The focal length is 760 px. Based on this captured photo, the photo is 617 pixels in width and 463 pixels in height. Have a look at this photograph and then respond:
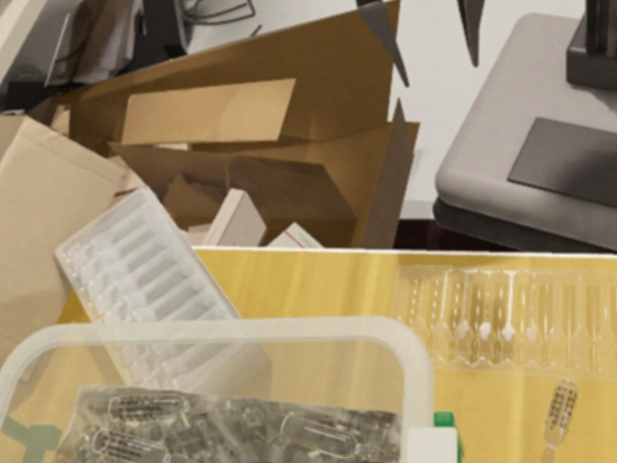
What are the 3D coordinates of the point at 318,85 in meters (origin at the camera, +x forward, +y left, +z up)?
(1.428, -0.019, 0.276)

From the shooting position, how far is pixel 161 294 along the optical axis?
67.6 centimetres

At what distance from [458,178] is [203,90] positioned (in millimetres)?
466

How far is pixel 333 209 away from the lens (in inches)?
51.25

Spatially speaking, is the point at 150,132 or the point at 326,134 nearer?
the point at 150,132

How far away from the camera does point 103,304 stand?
2.218 feet

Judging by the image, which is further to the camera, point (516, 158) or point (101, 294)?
point (516, 158)

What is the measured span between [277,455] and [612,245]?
2.970 feet

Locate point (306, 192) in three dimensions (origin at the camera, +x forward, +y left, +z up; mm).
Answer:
(1251, 3, 64)

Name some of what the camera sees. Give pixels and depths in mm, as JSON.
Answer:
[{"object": "ampoule", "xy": [300, 433], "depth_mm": 494}, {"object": "clear plastic vial tray", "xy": [578, 318], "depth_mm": 595}]

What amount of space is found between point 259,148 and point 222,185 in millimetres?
247

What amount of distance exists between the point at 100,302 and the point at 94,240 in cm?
7.0

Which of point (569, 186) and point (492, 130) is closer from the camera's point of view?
point (569, 186)

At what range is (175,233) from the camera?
696 mm

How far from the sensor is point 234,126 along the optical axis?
1213 millimetres

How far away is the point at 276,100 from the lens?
125.4cm

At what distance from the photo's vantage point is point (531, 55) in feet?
4.720

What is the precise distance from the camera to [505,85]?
55.69 inches
